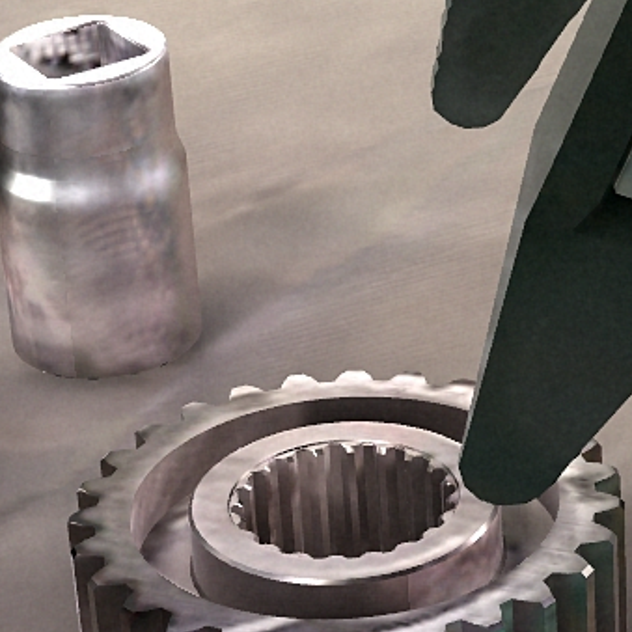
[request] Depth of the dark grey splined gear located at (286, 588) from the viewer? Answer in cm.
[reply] 31.3 cm, roughly.
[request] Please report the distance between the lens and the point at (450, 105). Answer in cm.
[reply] It's 34.8 cm away.
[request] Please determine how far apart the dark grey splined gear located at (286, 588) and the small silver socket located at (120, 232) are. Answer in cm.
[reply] Just about 8.0 cm.
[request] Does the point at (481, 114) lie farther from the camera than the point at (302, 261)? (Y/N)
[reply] N
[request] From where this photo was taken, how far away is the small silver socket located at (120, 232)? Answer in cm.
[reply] Roughly 38.1 cm.
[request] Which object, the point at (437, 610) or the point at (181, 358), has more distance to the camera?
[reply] The point at (181, 358) lies farther out.
